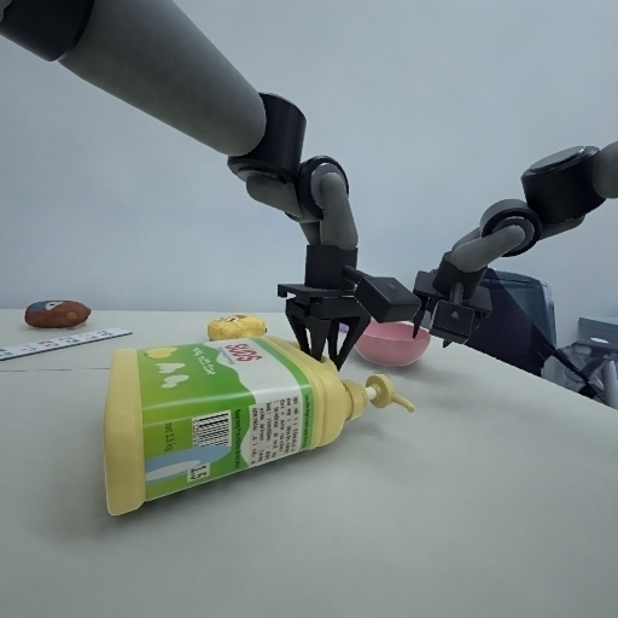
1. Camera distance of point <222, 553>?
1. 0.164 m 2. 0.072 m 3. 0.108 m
1.
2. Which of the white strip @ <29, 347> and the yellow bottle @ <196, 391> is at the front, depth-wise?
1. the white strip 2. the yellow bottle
2.
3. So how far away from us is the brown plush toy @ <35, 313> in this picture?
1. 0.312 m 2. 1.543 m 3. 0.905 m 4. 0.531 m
4.
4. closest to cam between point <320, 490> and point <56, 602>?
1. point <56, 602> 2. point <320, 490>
1.
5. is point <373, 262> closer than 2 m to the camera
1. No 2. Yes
2.
